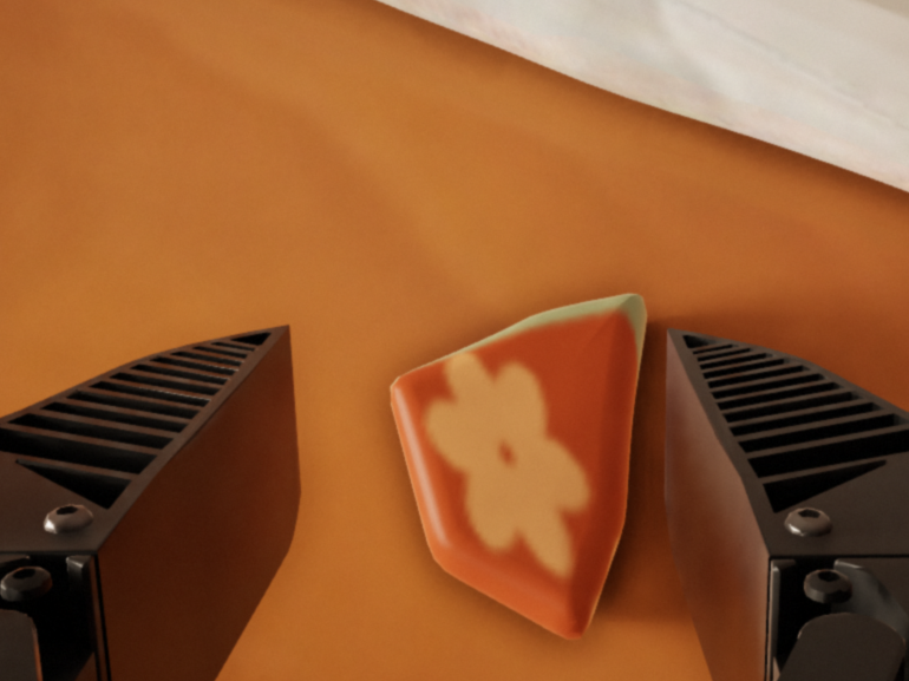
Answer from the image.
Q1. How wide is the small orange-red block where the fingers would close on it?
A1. 3.3 cm.

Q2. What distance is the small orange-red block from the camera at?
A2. 18.1 cm.

